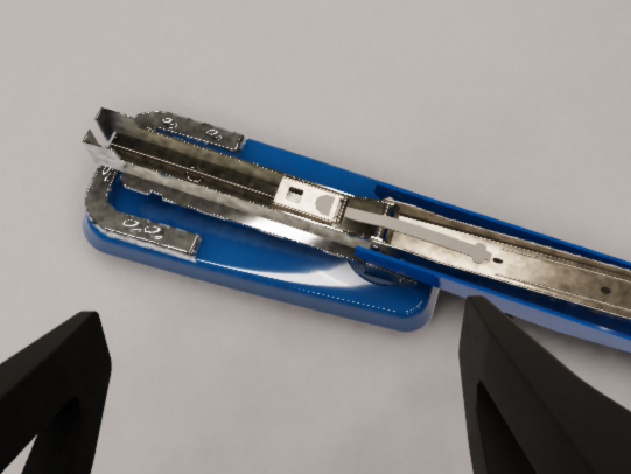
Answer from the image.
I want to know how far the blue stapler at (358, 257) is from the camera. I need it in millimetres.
227mm
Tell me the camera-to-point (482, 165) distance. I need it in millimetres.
263mm
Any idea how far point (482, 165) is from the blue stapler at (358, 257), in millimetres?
73mm
